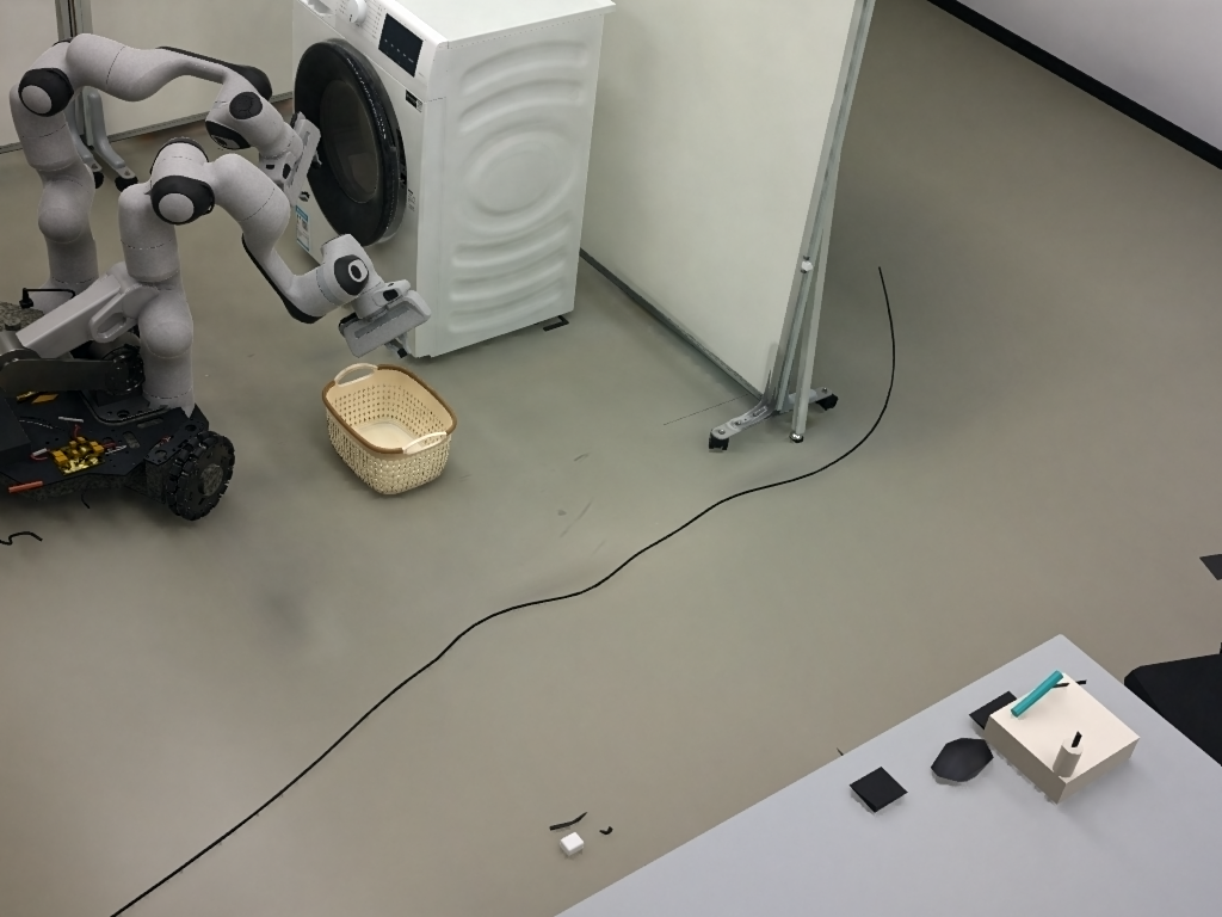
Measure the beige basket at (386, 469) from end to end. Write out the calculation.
Real span ≈ 32.6 cm
Edge pixels: (337, 374), (438, 476)
Span in pixels = sqrt((438 - 337)^2 + (476 - 374)^2) = 144 px
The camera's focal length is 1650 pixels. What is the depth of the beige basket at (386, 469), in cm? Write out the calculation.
Distance = focal length * real span / span in pixels = 1650 * 32.6 / 144 = 373.5 cm
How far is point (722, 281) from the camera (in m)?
3.975
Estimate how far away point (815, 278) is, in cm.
376.1
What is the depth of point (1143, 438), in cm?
417.8
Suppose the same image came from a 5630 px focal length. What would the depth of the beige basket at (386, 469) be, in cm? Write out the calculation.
Distance = focal length * real span / span in pixels = 5630 * 32.6 / 144 = 1274.6 cm
